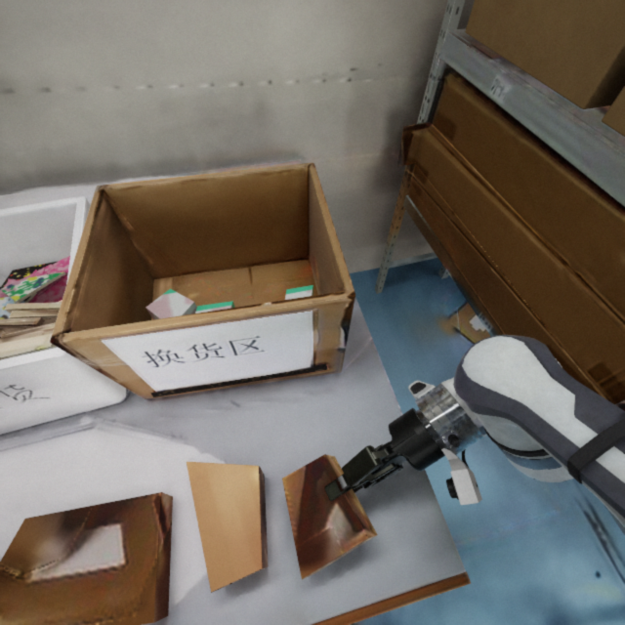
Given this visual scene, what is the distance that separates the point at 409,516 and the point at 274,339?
37.8cm

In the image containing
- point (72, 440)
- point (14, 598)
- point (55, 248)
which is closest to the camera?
point (14, 598)

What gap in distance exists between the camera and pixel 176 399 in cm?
68.9

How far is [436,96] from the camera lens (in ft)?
3.33

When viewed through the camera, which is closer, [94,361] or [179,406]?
[94,361]

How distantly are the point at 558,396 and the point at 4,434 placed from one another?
34.93 inches

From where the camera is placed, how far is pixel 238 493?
1.702ft

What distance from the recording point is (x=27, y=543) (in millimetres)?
501

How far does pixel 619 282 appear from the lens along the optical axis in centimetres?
62.9

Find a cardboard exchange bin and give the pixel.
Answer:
(202,229)

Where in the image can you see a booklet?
(39,308)

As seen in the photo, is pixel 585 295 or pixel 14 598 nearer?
pixel 14 598

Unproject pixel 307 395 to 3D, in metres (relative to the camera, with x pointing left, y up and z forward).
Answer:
(0.011, -0.171, 0.697)

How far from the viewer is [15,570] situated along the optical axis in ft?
1.58

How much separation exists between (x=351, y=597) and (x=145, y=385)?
48.5 centimetres

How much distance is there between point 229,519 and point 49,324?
436mm

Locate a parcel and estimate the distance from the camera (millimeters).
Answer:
[313,525], 484 millimeters

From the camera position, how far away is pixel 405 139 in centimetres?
108.6

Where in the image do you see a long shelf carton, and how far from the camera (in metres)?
(570,315), 0.724 metres

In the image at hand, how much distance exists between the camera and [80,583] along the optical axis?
18.71 inches

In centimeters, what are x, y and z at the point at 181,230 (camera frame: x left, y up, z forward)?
(28.8, 17.9, 74.6)
